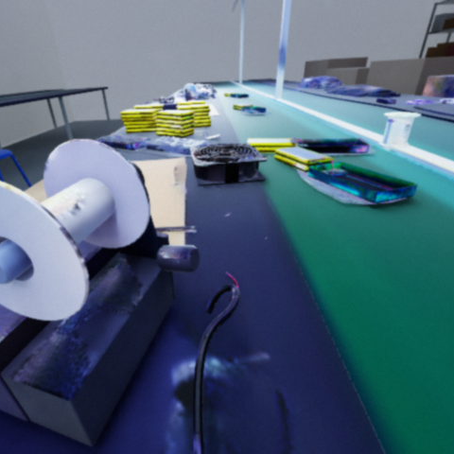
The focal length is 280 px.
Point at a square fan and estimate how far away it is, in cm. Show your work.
Location: (237, 167)
Edges: (193, 166), (266, 160)
Apparent size = sqrt((266 - 193)^2 + (166 - 160)^2) = 73 px
Physical size: about 12.7 cm
Distance from the camera = focal length * physical size / apparent size = 280 * 12.7 / 73 = 48.7 cm
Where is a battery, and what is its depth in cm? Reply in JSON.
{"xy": [183, 117], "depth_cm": 82.8}
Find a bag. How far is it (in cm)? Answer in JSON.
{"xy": [320, 184], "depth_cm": 46.3}
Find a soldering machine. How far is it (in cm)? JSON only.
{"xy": [8, 306], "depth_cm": 13.1}
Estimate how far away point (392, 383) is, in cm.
17.8
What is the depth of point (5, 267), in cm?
10.4
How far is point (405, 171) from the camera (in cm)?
51.8
